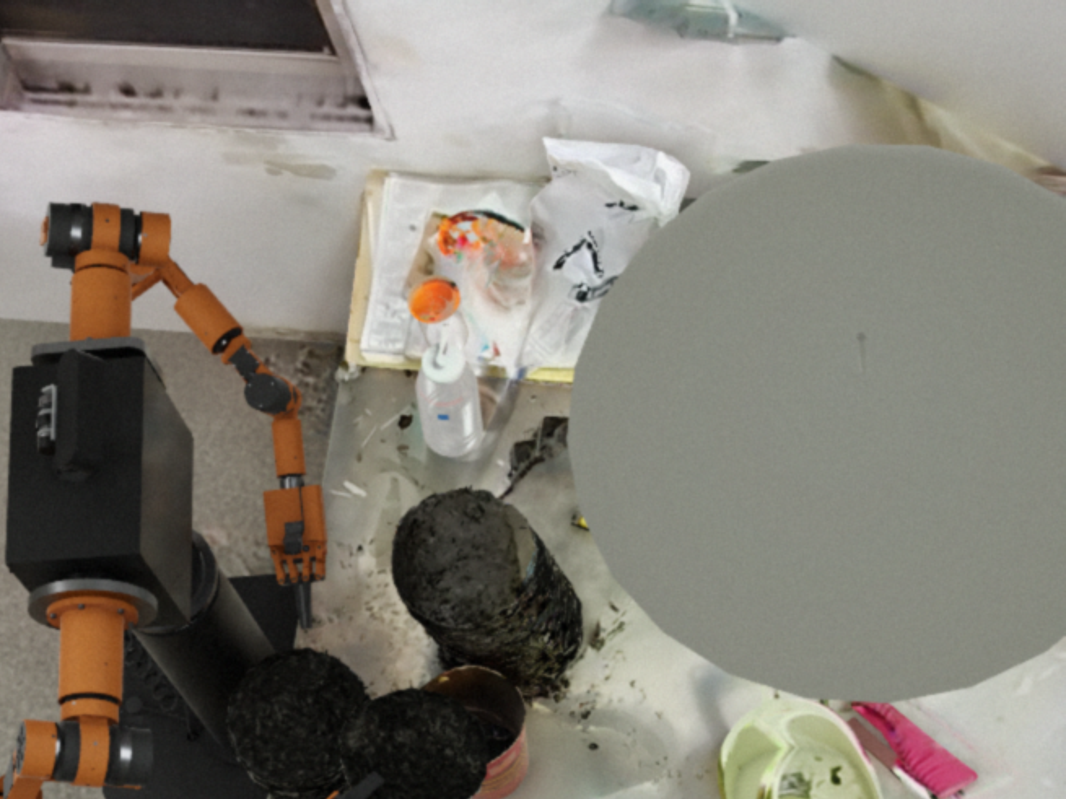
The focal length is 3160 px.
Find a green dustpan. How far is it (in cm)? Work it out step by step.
Location: (827, 791)
Endpoints: (719, 793), (867, 756)
Size in pixels = √((867 - 719)² + (793 - 756)²) = 153 px
Real size ≈ 21.7 cm
Depth = focal length · real size / size in pixels = 3160 · 21.7 / 153 = 448.2 cm
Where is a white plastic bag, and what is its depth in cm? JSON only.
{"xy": [581, 249], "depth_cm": 487.6}
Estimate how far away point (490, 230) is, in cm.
495.3
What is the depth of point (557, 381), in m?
4.852
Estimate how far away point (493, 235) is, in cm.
495.0
